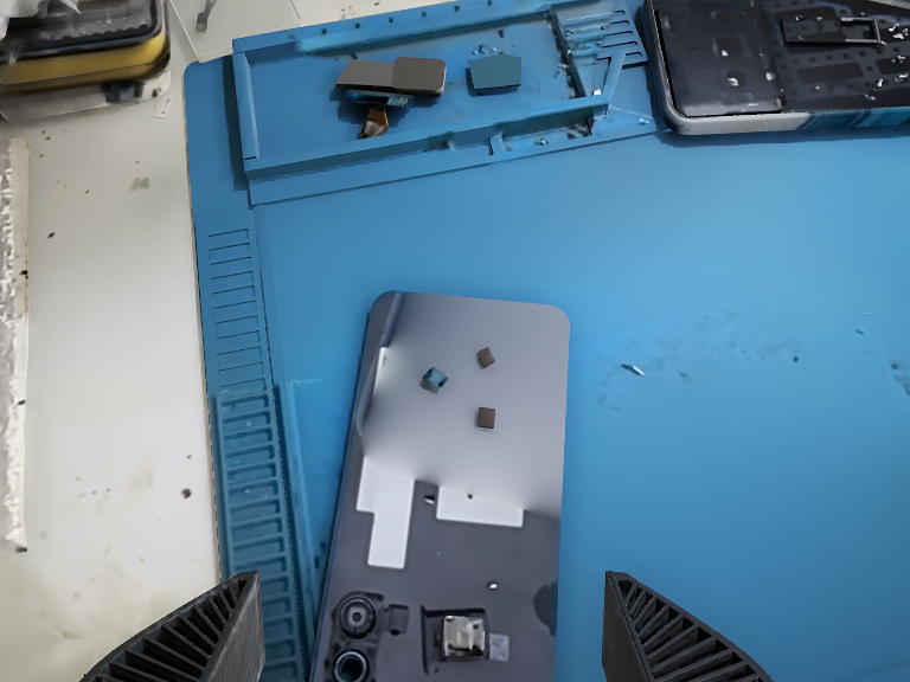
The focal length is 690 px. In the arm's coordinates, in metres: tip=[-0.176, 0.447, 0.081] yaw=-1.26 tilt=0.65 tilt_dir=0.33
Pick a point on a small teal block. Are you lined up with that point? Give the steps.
Small teal block: at (500, 77)
Going straight down, the gripper lands at: (457, 584)
Error right in the picture ≈ 0.018 m
Error up in the picture ≈ 0.203 m
Picture right, in the arm's axes = (cos(yaw), sin(yaw)) = (cos(-1.26), sin(-1.26)) = (0.306, -0.952)
Picture up, in the arm's axes = (-sin(yaw), cos(yaw)) = (0.952, 0.306)
Move = error right * picture right + error up * picture up = 0.018 * (0.306, -0.952) + 0.203 * (0.952, 0.306) = (0.199, 0.045) m
Goal = tip + move = (-0.176, 0.447) + (0.199, 0.045) = (0.023, 0.492) m
Distance to move = sqrt(0.199^2 + 0.045^2) = 0.204 m
Lined up (within 0.02 m)? 0.204 >= 0.02, so no
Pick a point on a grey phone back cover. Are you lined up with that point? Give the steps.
Grey phone back cover: at (468, 521)
Going straight down, the gripper lands at: (457, 584)
Error right in the picture ≈ 0.003 m
Error up in the picture ≈ 0.019 m
Picture right, in the arm's axes = (cos(yaw), sin(yaw)) = (cos(-1.26), sin(-1.26)) = (0.306, -0.952)
Picture up, in the arm's axes = (-sin(yaw), cos(yaw)) = (0.952, 0.306)
Move = error right * picture right + error up * picture up = 0.003 * (0.306, -0.952) + 0.019 * (0.952, 0.306) = (0.019, 0.003) m
Goal = tip + move = (-0.176, 0.447) + (0.019, 0.003) = (-0.157, 0.450) m
Distance to move = sqrt(0.019^2 + 0.003^2) = 0.019 m
Lined up (within 0.02 m)? 0.019 < 0.02, so yes
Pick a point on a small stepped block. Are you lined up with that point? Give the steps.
Small stepped block: at (384, 75)
Going straight down, the gripper lands at: (457, 584)
Error right in the picture ≈ -0.031 m
Error up in the picture ≈ 0.201 m
Picture right, in the arm's axes = (cos(yaw), sin(yaw)) = (cos(-1.26), sin(-1.26)) = (0.306, -0.952)
Picture up, in the arm's axes = (-sin(yaw), cos(yaw)) = (0.952, 0.306)
Move = error right * picture right + error up * picture up = -0.031 * (0.306, -0.952) + 0.201 * (0.952, 0.306) = (0.182, 0.091) m
Goal = tip + move = (-0.176, 0.447) + (0.182, 0.091) = (0.006, 0.538) m
Distance to move = sqrt(0.182^2 + 0.091^2) = 0.203 m
Lined up (within 0.02 m)? 0.203 >= 0.02, so no
